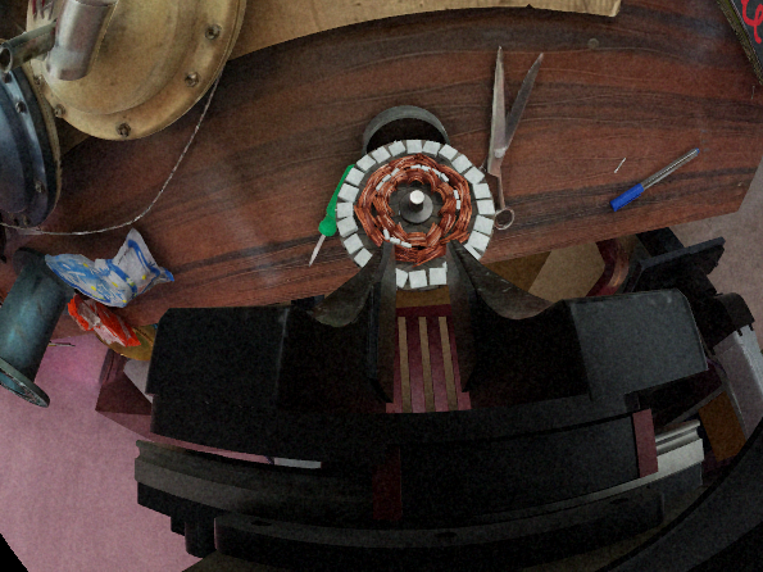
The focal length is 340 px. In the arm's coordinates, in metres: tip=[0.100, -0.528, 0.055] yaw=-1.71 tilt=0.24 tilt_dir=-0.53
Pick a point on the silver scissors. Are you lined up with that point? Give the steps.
Silver scissors: pixel (500, 128)
Spot straight below the gripper: (392, 112)
Error right in the image: about 0.087 m
Error up in the image: about -0.017 m
Image right, in the arm's axes = (cos(yaw), sin(yaw)) = (cos(-1.71), sin(-1.71)) = (-0.139, -0.990)
Image up, in the arm's axes = (-sin(yaw), cos(yaw)) = (0.990, -0.139)
Move = error right * image right + error up * image up = 0.087 * (-0.139, -0.990) + (-0.017) * (0.990, -0.139) = (-0.029, -0.084) m
New position = tip + move = (0.100, -0.528) + (-0.029, -0.084) = (0.071, -0.612) m
Length of the move = sqrt((-0.029)^2 + (-0.084)^2) = 0.089 m
Lined up (within 0.02 m)? 0.089 >= 0.02, so no
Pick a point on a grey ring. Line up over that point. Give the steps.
Grey ring: pixel (422, 113)
Spot straight below the gripper: (392, 112)
Error right in the image: about 0.021 m
Error up in the image: about 0.003 m
Image right, in the arm's axes = (cos(yaw), sin(yaw)) = (cos(-1.71), sin(-1.71)) = (-0.139, -0.990)
Image up, in the arm's axes = (-sin(yaw), cos(yaw)) = (0.990, -0.139)
Move = error right * image right + error up * image up = 0.021 * (-0.139, -0.990) + 0.003 * (0.990, -0.139) = (0.000, -0.021) m
New position = tip + move = (0.100, -0.528) + (0.000, -0.021) = (0.100, -0.549) m
Length of the move = sqrt(0.000^2 + (-0.021)^2) = 0.021 m
Lined up to begin with (within 0.02 m)? 0.021 >= 0.02, so no
